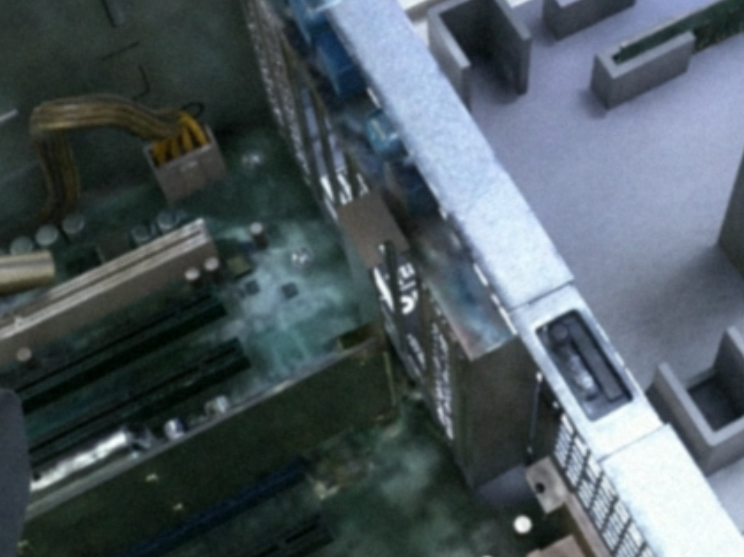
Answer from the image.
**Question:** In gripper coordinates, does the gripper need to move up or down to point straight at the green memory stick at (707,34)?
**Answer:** down

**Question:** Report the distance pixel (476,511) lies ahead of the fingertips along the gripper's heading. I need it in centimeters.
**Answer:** approximately 22.1 centimeters

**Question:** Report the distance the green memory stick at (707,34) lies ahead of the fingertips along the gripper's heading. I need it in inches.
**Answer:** approximately 13.7 inches

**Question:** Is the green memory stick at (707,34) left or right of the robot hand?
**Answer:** right

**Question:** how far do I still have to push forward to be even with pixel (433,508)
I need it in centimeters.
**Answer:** approximately 22.3 centimeters

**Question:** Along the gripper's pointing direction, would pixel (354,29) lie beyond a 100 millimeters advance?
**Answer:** yep

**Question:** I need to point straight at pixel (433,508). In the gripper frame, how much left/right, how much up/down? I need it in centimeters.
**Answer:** right 0.6 centimeters, then down 16.3 centimeters

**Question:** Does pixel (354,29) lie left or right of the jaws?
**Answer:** left

